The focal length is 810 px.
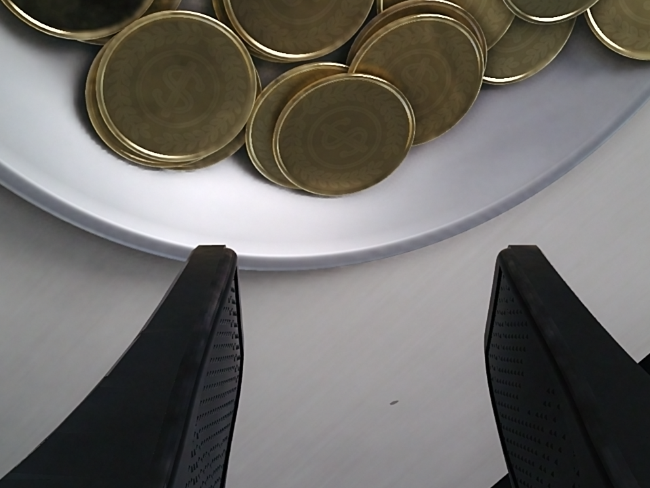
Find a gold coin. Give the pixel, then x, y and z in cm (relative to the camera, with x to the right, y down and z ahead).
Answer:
[351, 149], at (0.6, -2.2, 19.2)

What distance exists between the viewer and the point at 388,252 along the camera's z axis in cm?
20.0

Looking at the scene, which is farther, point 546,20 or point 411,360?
point 411,360

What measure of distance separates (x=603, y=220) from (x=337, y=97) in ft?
0.337

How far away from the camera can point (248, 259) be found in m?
0.190

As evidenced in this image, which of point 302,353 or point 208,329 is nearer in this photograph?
point 208,329

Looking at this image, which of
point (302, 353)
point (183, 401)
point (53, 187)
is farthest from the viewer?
point (302, 353)

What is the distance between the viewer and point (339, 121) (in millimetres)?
186

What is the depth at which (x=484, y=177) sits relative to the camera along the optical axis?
0.204m

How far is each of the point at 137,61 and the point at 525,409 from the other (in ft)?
0.350

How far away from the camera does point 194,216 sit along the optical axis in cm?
18.8

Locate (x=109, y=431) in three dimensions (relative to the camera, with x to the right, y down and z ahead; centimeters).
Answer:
(-2.2, 1.9, 8.4)

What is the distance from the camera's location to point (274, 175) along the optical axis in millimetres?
195

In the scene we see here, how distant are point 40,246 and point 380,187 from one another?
8.4 cm

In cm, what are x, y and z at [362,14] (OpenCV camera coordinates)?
(0.8, -5.1, 17.8)

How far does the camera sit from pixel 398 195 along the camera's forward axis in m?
0.204

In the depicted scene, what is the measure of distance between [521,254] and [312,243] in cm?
8.5

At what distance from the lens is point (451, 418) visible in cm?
26.9
